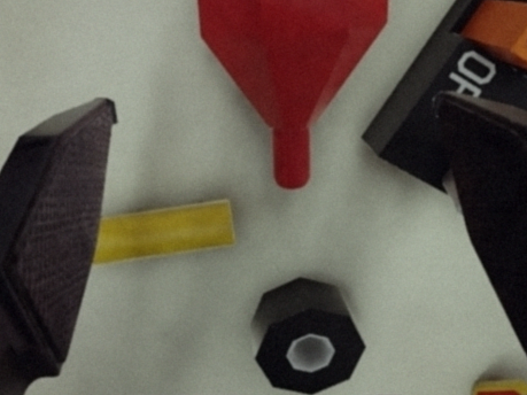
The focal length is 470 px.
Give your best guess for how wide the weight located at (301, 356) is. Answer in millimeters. About 45 millimeters across.
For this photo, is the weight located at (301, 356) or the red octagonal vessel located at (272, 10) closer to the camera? The red octagonal vessel is in front.
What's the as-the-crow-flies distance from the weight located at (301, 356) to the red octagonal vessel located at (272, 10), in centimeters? Estimated: 16 centimeters.
